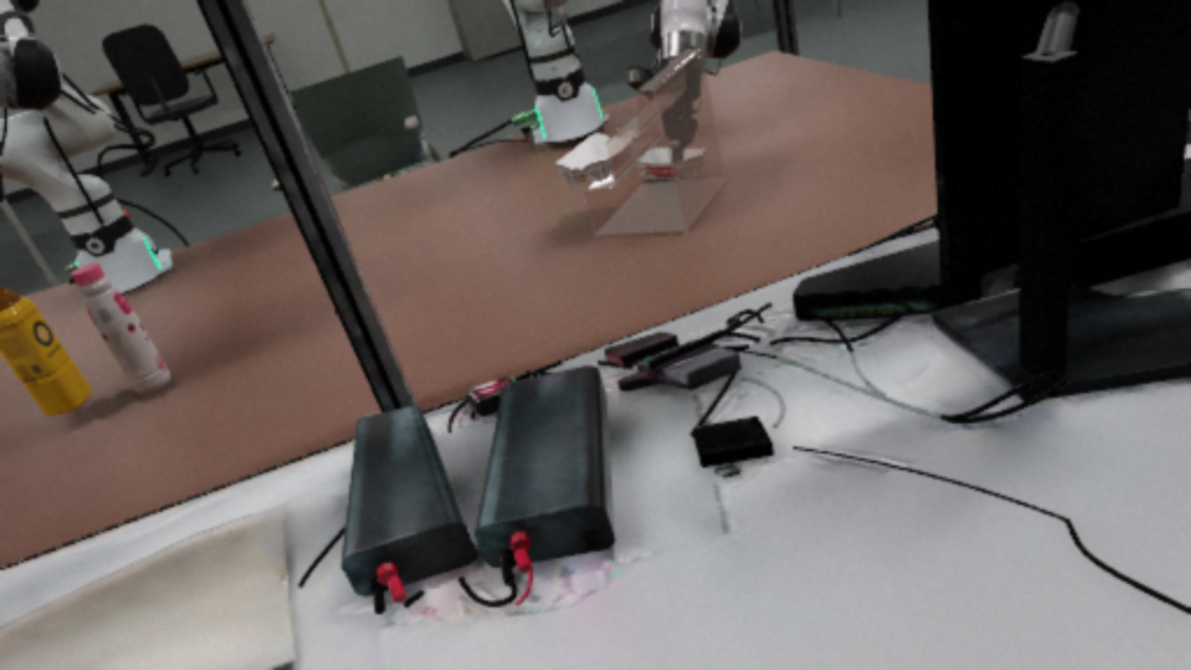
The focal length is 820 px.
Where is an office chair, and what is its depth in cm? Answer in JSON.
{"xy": [350, 122], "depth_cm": 293.6}
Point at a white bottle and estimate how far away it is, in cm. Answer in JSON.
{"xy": [140, 371], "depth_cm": 127.3}
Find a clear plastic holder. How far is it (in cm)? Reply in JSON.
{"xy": [671, 89], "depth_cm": 127.2}
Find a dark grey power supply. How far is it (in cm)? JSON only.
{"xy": [415, 526], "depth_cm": 76.1}
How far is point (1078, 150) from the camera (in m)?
0.825
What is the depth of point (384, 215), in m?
1.813
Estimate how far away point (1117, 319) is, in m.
0.834
